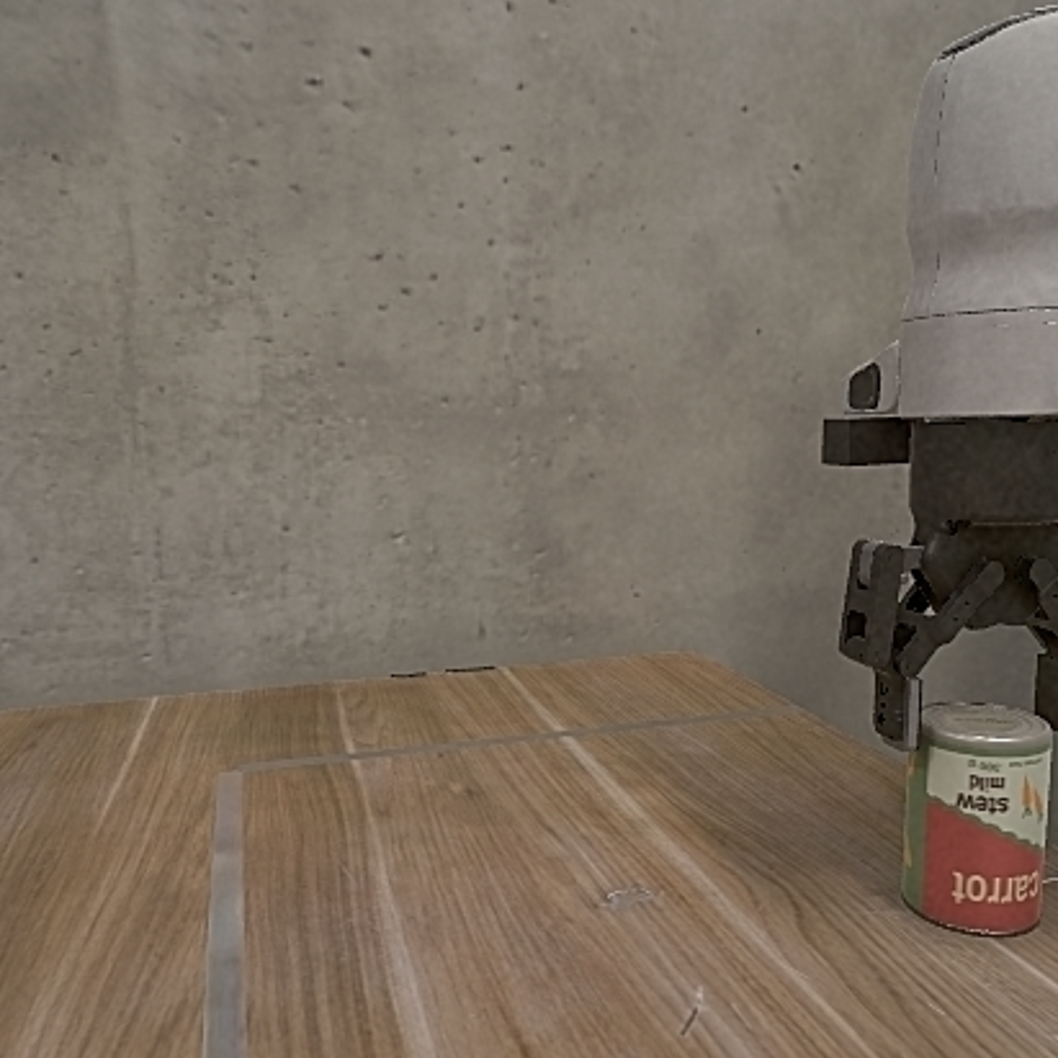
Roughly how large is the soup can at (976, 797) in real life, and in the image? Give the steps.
True size ≈ 11.7 cm
Endpoints: (968, 934), (982, 702)
Size in the image = √((982 - 968)² + (934 - 702)²) = 232 px
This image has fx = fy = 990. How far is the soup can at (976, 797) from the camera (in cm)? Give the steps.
Depth = focal length × true size / size in the image = 990 × 11.7 / 232 = 49.9 cm
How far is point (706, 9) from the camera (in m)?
0.976
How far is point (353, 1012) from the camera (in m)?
0.441
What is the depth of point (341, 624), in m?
0.988
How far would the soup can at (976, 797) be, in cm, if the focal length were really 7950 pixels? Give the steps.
Depth = focal length × true size / size in the image = 7950 × 11.7 / 232 = 400.9 cm
